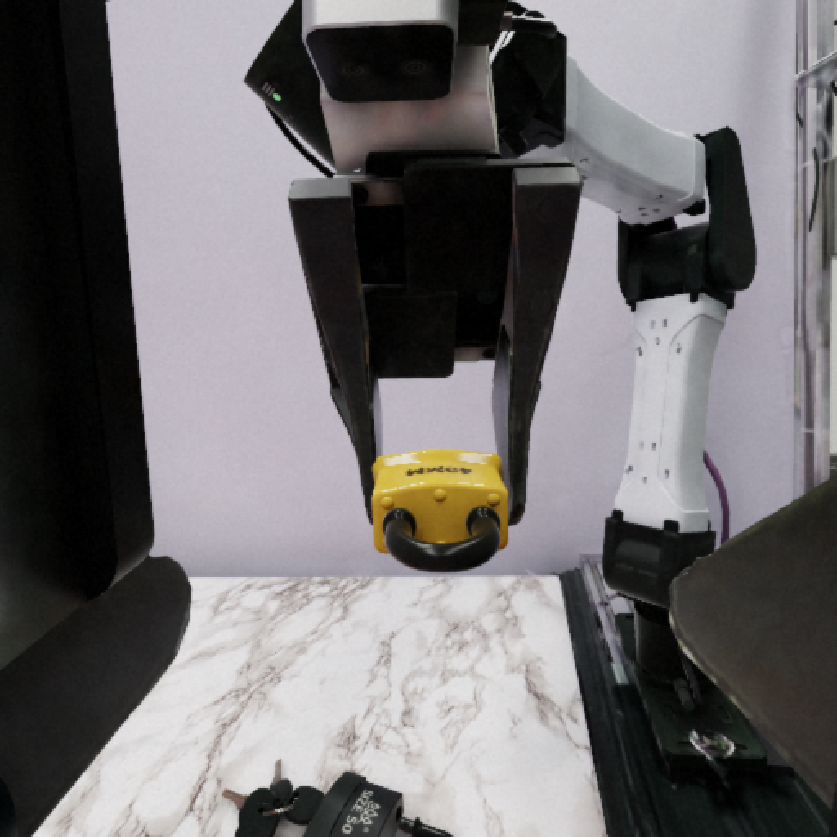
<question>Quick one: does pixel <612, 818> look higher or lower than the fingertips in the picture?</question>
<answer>lower</answer>
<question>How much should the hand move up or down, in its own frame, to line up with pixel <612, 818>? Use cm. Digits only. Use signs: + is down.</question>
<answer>+28.5</answer>
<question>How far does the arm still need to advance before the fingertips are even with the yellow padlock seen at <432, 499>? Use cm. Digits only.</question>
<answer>5.1</answer>
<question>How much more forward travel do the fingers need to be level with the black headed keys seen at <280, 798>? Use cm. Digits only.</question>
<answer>21.3</answer>
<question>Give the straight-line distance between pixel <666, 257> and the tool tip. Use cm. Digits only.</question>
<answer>41.1</answer>
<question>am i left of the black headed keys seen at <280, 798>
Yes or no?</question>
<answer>no</answer>
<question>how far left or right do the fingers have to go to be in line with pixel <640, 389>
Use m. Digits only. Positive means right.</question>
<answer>+0.188</answer>
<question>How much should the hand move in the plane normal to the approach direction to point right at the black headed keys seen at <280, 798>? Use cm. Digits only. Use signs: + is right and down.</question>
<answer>(-10.4, +28.6)</answer>
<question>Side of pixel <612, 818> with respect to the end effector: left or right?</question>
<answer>right</answer>
